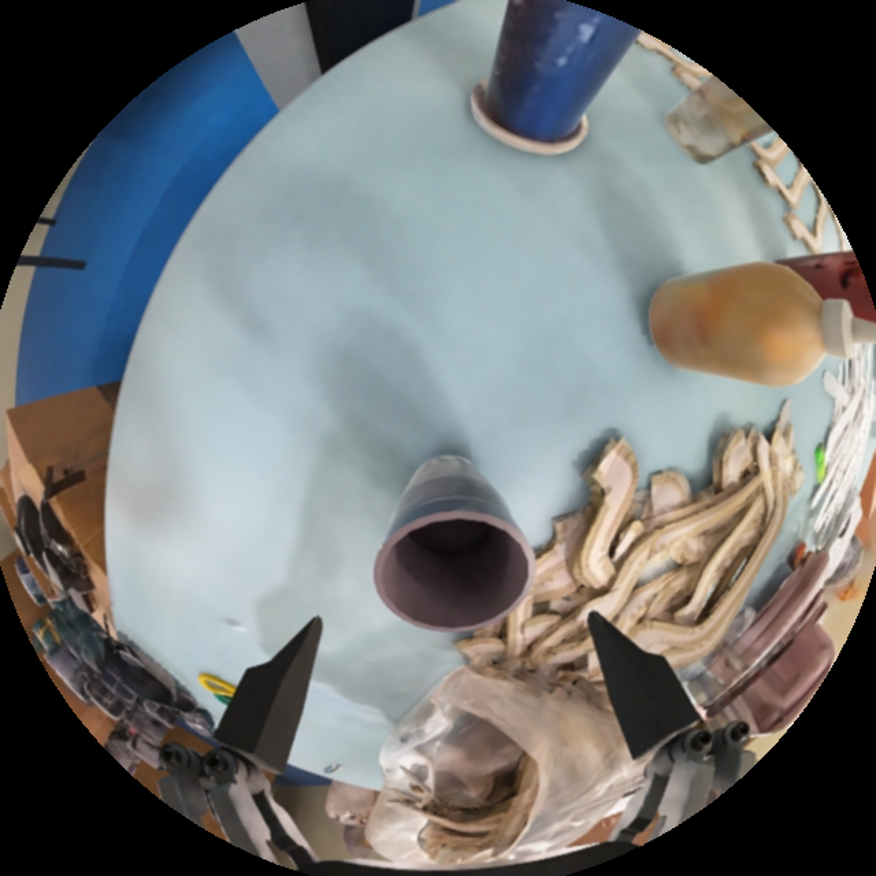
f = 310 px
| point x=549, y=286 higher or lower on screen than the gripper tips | higher |
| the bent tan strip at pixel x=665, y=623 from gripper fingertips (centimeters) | 25 |
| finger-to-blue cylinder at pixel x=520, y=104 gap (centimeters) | 27 |
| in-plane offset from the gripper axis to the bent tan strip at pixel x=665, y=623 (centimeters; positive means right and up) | +21, -13 |
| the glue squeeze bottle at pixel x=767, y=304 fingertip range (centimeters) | 19 |
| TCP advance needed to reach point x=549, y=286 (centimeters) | 11 |
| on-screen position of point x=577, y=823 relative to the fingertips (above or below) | below |
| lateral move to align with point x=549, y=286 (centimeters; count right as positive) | +6 |
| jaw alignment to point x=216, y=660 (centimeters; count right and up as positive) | -32, -29 |
